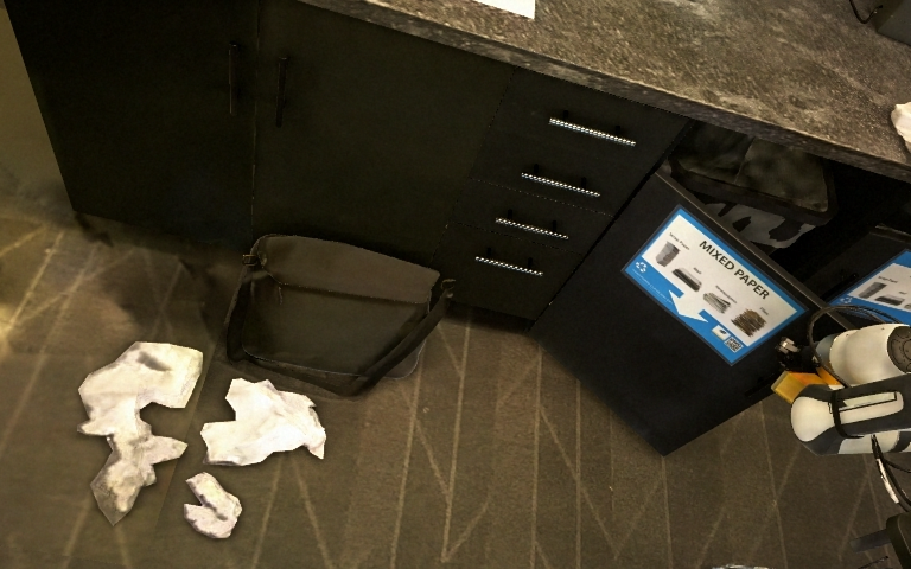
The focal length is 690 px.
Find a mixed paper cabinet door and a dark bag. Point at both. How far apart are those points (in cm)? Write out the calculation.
Mixed paper cabinet door: pixel (657, 362), depth ≈ 153.1 cm
Dark bag: pixel (300, 293), depth ≈ 150.5 cm
Gap in the image plane ≈ 80.0 cm
Depth gap = 153.1 - 150.5 = 2.6 cm
Total distance = √(gap in the image plane² + depth gap²) = √(80.0² + 2.6²) = 80.0 cm
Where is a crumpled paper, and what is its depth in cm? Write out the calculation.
Pixel: (290, 420)
Edges: (205, 423), (318, 418)
Size in pixels = √((318 - 205)² + (423 - 418)²) = 113 px
Actual size ≈ 23.8 cm
Depth = focal length · actual size / size in pixels = 690 · 23.8 / 113 = 145.3 cm
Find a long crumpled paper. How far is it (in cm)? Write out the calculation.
Pixel: (123, 474)
Edges: (112, 524), (147, 342)
Size in pixels = √((147 - 112)² + (524 - 342)²) = 185 px
Actual size ≈ 37.5 cm
Depth = focal length · actual size / size in pixels = 690 · 37.5 / 185 = 139.9 cm
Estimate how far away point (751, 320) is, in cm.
129.5
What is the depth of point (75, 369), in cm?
147.2
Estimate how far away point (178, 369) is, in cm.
147.7
